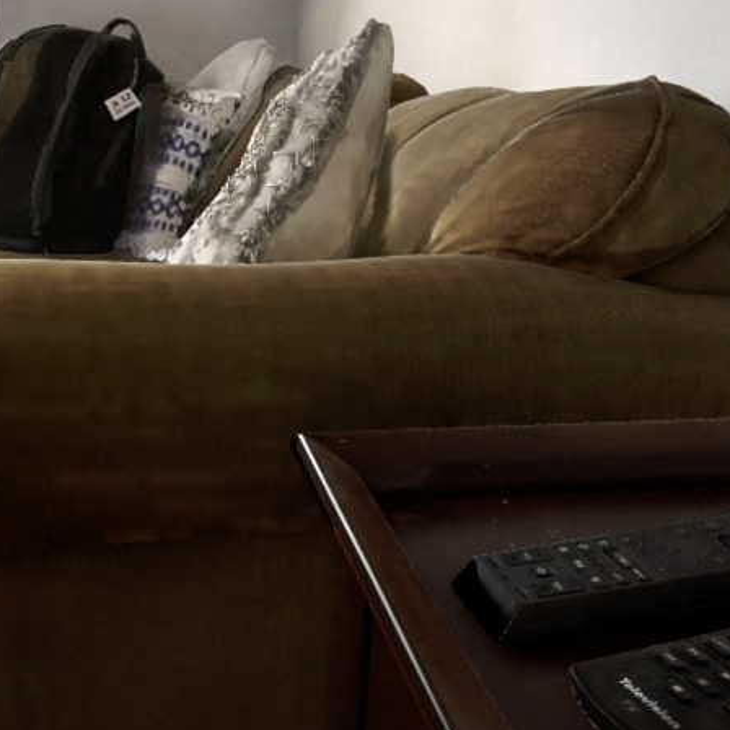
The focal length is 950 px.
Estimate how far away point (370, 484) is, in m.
0.471
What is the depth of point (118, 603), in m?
0.740
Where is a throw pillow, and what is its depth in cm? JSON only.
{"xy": [299, 158], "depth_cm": 85.7}
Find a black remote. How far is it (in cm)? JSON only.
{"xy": [646, 709], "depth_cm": 28.5}
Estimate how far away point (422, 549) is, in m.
0.429
